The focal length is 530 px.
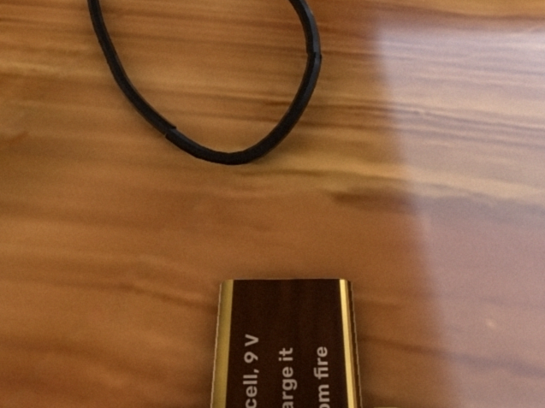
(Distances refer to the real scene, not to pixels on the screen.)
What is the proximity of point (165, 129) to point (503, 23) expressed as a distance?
10.8 cm

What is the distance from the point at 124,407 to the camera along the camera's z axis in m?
0.101

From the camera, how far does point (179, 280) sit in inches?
4.51

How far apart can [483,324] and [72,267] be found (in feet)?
0.289

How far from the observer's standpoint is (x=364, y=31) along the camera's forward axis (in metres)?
0.157

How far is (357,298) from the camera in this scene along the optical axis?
111 millimetres

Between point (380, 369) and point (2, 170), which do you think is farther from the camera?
point (2, 170)

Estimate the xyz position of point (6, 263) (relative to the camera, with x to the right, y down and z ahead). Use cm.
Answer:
(-5.7, 1.3, 11.8)

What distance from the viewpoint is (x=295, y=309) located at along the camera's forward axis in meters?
0.092

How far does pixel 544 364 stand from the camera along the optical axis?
0.102 meters

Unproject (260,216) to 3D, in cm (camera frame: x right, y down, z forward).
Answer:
(-0.3, 0.3, 12.2)

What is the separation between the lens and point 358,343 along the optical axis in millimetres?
106

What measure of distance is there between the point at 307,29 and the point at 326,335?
0.075 m

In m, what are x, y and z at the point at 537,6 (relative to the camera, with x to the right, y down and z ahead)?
(0.085, -0.063, 0.162)

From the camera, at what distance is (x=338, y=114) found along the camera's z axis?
0.139 meters

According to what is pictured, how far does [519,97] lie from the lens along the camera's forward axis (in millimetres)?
141

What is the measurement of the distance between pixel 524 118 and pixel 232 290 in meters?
0.094

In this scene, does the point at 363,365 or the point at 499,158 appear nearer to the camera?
the point at 363,365

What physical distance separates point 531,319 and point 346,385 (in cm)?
4.8

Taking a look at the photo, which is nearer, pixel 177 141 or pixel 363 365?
pixel 363 365

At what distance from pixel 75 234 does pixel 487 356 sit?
92 millimetres
